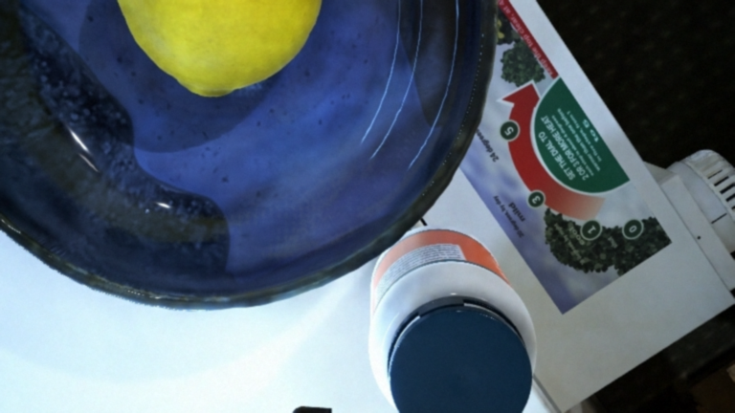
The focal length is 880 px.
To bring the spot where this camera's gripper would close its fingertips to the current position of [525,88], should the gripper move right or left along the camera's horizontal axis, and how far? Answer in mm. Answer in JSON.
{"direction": "right", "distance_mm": 56}

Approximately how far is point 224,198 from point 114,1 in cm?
8.1

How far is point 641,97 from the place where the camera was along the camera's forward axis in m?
1.092

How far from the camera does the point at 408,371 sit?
0.239 meters

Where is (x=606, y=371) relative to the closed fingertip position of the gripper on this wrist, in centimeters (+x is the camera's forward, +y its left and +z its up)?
(34.9, -10.8, -5.1)

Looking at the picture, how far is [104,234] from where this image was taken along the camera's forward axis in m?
0.304

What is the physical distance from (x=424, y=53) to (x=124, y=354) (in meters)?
0.171

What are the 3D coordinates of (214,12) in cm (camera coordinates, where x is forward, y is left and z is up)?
(26.0, 4.5, 5.7)

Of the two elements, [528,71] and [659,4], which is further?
[659,4]

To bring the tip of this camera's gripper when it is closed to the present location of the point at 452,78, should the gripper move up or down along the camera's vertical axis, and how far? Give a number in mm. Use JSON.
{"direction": "up", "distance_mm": 88}

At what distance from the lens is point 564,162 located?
0.500 meters

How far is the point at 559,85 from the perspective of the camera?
0.493m

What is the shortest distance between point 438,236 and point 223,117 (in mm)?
90

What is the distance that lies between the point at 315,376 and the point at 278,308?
0.031 meters

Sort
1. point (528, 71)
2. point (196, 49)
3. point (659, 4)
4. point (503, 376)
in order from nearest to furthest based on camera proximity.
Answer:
point (503, 376)
point (196, 49)
point (528, 71)
point (659, 4)

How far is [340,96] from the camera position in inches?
12.31

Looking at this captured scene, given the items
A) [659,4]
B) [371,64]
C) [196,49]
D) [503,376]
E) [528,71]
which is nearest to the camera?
[503,376]

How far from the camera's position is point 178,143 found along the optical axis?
323mm

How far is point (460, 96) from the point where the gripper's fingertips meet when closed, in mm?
135

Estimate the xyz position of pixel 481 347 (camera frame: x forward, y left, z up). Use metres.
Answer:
(0.238, -0.031, -0.038)

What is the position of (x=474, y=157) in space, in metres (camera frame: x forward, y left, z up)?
(0.501, -0.061, 0.028)

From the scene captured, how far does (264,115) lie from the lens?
1.053ft

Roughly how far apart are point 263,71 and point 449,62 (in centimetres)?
6.0

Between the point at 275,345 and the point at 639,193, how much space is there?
0.828 ft

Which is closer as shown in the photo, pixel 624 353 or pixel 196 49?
pixel 196 49

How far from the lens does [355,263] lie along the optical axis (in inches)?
11.02

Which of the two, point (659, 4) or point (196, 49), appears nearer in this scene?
point (196, 49)
